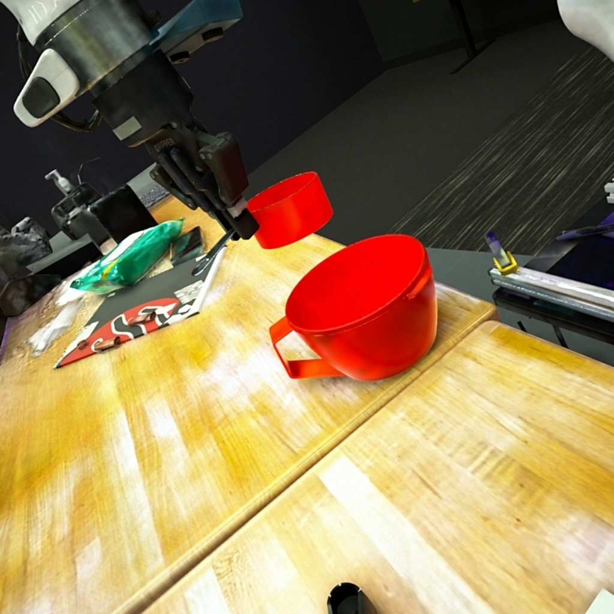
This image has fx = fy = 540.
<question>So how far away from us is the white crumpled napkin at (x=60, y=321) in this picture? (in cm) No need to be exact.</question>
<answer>It's 111 centimetres away.</answer>
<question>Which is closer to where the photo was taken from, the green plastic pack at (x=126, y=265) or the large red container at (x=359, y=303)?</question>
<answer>The large red container is closest.</answer>
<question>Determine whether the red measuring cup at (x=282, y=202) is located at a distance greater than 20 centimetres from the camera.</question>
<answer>yes</answer>
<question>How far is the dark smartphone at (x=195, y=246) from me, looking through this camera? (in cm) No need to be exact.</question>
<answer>Around 103 centimetres.</answer>
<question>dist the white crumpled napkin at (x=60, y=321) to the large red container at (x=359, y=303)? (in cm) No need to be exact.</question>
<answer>It comes to 79 centimetres.</answer>
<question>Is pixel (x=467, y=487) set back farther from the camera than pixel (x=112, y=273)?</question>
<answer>no</answer>
